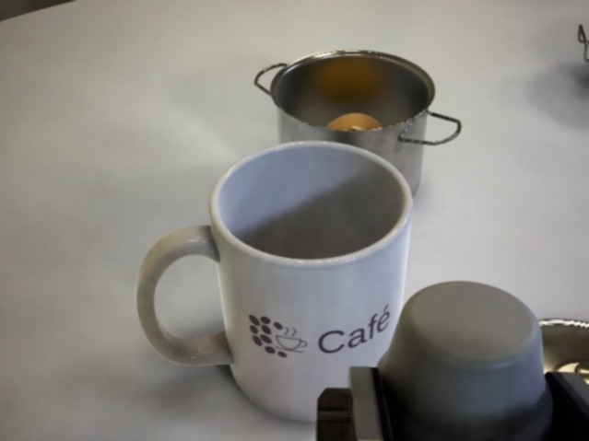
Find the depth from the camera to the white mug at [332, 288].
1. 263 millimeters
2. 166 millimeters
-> 1
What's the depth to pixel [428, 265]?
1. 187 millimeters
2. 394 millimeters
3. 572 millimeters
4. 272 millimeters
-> 2
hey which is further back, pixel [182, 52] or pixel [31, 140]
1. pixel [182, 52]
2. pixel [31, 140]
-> 1
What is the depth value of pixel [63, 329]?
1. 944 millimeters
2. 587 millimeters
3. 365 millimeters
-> 3
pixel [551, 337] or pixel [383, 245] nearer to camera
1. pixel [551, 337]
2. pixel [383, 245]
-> 2
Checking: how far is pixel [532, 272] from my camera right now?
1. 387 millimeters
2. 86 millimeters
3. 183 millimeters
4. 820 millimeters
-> 1
